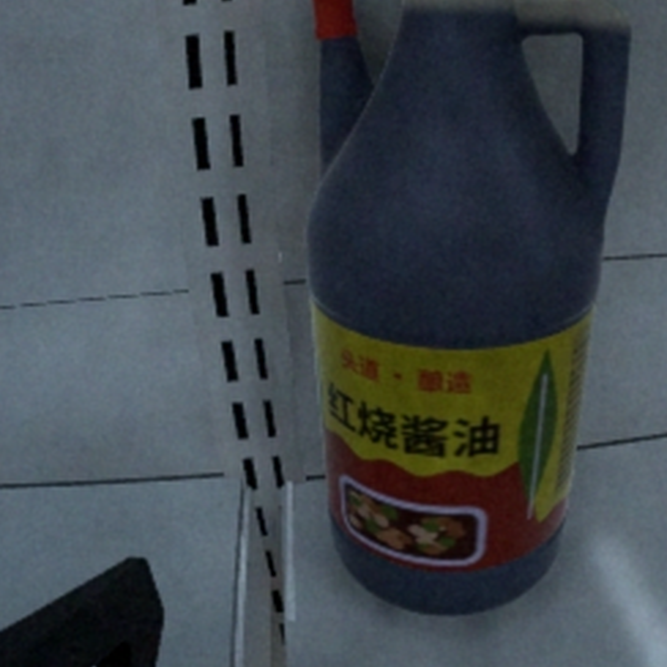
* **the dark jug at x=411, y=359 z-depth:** 17.5 cm
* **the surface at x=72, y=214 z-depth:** 23.8 cm
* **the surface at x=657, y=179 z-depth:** 24.2 cm
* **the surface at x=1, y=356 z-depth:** 26.3 cm
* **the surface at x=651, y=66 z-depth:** 22.1 cm
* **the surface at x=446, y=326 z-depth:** 16.8 cm
